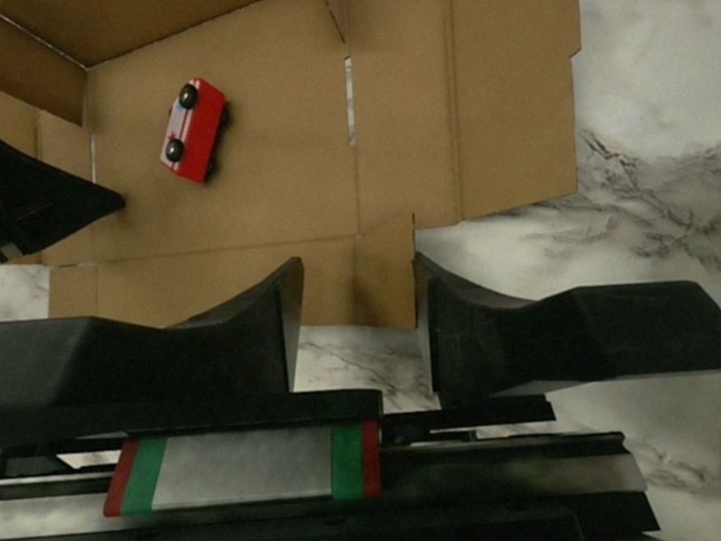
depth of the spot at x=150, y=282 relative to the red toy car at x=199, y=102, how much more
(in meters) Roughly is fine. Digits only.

0.04

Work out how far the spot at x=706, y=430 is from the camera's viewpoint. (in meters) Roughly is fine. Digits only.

0.12

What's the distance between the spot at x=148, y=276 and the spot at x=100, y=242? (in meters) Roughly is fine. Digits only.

0.07

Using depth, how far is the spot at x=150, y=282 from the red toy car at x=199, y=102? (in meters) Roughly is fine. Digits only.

0.15

